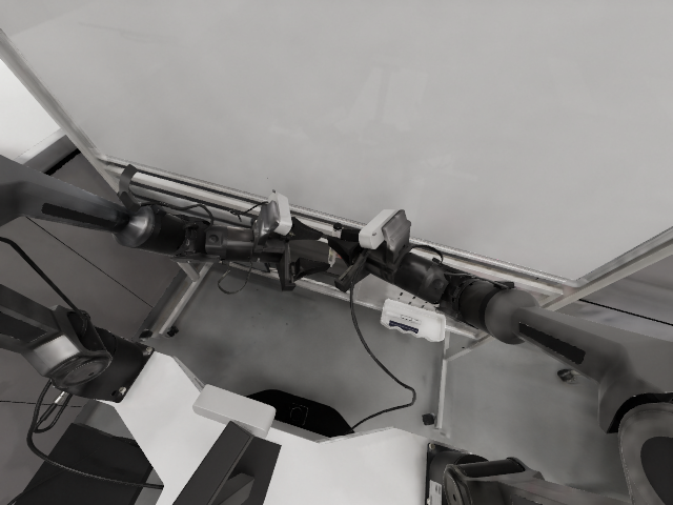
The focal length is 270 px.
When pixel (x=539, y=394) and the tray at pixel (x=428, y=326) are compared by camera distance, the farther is pixel (x=539, y=394).
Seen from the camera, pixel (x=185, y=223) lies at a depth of 38.1 cm.
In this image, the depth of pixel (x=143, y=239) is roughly 32.4 cm.
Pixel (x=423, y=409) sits 111.8 cm from the camera.
